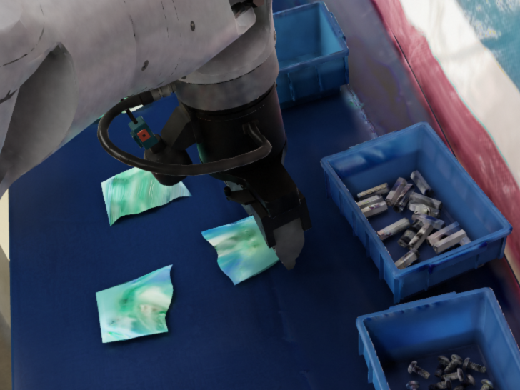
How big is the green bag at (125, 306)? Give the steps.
Physical size ≈ 5.9 cm
Edges: (98, 312), (171, 297)
Size in the image = sqrt((171 - 98)^2 + (312 - 297)^2) = 75 px
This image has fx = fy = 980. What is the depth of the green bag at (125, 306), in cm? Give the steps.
Distance = focal length * physical size / size in the image = 980 * 5.9 / 75 = 77.1 cm
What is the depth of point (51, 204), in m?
0.894
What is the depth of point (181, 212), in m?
0.861
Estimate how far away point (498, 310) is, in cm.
67.7
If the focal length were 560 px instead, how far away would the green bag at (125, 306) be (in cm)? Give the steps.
Distance = focal length * physical size / size in the image = 560 * 5.9 / 75 = 44.1 cm
